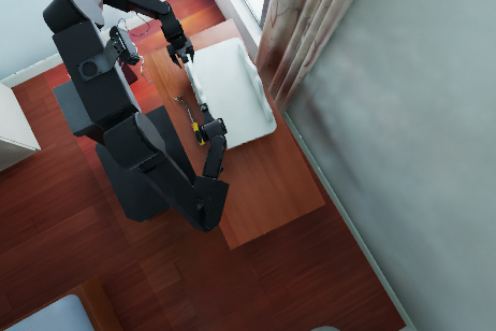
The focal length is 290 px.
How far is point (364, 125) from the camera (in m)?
1.245
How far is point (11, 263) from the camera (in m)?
1.967
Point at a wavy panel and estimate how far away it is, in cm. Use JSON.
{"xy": [264, 104], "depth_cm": 126.2}
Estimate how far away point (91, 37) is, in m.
0.745
